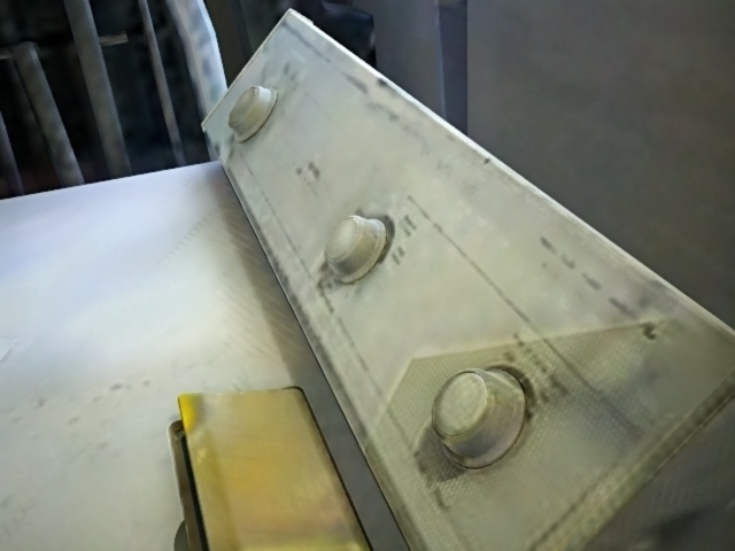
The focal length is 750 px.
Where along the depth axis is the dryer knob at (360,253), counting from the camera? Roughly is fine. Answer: approximately 49 cm
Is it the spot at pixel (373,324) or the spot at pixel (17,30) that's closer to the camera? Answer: the spot at pixel (373,324)
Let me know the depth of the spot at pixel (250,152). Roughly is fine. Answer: approximately 75 cm
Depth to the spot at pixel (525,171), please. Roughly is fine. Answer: approximately 103 cm
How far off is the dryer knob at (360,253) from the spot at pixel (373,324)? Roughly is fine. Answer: approximately 5 cm
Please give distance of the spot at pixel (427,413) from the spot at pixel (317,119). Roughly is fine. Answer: approximately 36 cm
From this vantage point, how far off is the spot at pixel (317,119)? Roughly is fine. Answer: approximately 67 cm
